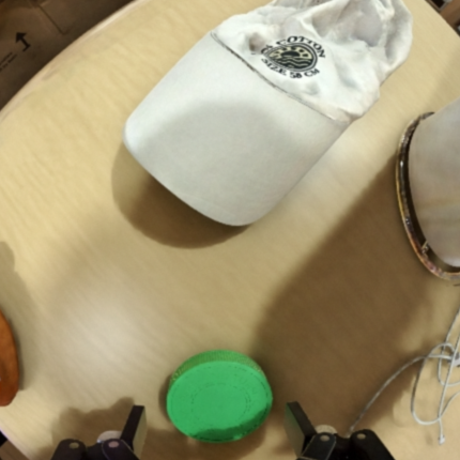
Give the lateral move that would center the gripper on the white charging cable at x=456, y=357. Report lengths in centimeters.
23.1 cm right

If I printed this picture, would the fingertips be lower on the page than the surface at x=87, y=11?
yep

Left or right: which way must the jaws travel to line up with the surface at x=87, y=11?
left

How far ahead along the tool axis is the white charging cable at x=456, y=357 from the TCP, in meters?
0.005 m

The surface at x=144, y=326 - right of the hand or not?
nope

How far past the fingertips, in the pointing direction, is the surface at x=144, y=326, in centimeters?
1.8 cm

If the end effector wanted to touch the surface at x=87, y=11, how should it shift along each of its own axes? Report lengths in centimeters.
12.6 cm left, 33.9 cm up, 2.7 cm forward

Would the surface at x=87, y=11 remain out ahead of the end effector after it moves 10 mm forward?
yep

